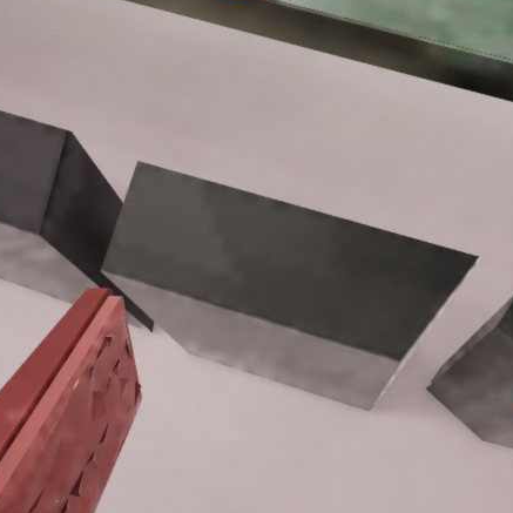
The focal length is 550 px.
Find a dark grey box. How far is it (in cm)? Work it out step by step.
Location: (312, 269)
Opposite edges: (109, 244), (425, 334)
Size in pixels = sqrt((425 - 109)**2 + (334 - 244)**2) = 329 px
Actual size ~ 33.5 cm
Depth = focal length * actual size / size in pixels = 550 * 33.5 / 329 = 56.0 cm
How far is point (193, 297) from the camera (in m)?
0.55
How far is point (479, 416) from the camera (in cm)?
79.1
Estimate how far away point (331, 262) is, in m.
0.56
